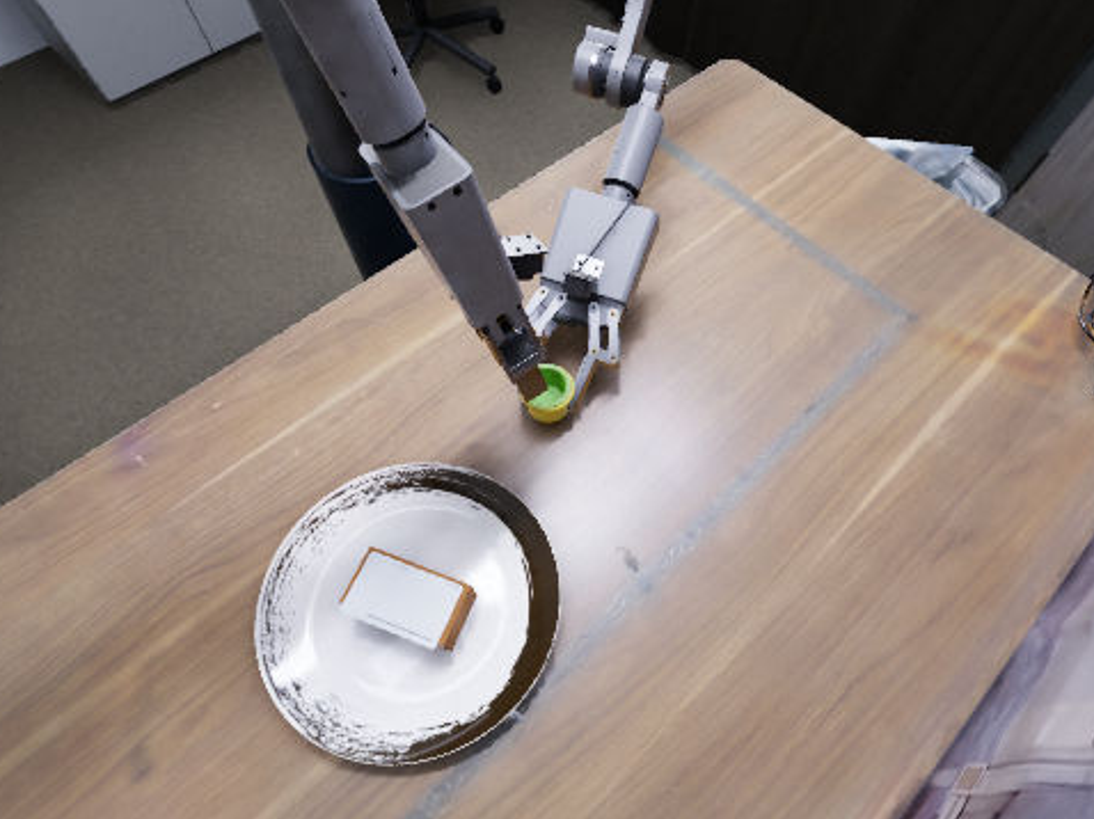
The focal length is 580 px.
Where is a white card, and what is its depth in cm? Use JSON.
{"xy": [419, 598], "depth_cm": 48.4}
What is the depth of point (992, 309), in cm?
68.4
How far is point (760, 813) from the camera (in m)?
0.47
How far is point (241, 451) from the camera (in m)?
0.58
